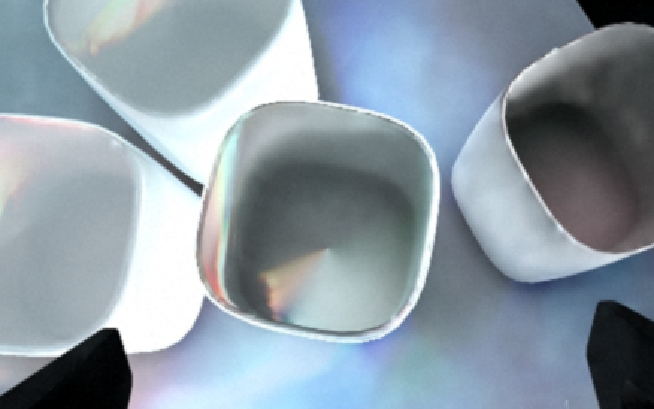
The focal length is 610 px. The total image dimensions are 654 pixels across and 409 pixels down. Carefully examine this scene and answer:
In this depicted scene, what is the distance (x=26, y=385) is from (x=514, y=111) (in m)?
0.216

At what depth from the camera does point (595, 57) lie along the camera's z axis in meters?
0.220

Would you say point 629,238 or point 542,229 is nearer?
point 542,229

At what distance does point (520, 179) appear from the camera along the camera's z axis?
0.623 ft

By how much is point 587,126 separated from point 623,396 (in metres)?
0.193

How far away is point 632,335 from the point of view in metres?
0.095

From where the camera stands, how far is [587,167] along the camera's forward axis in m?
0.266

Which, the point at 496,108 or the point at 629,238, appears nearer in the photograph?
the point at 496,108

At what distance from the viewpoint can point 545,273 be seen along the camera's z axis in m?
0.227

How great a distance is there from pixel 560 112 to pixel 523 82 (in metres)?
0.068

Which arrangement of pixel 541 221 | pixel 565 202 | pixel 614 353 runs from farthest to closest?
pixel 565 202, pixel 541 221, pixel 614 353

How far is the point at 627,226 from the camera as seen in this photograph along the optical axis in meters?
0.257

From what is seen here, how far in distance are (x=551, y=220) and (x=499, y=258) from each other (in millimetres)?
72

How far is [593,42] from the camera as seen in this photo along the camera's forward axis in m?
0.204

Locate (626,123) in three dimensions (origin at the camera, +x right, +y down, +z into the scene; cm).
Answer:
(12.4, -3.4, 24.4)

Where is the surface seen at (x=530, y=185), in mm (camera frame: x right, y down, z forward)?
(64, -6, 185)

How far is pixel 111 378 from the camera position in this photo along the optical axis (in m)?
0.110

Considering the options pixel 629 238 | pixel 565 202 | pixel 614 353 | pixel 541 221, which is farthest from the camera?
pixel 565 202

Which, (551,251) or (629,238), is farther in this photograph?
(629,238)

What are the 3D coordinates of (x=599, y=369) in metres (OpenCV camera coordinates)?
(0.050, 0.030, 0.109)

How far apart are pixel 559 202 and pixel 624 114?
0.046 meters

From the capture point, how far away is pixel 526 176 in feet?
0.610

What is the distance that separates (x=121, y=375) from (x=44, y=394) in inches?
1.06
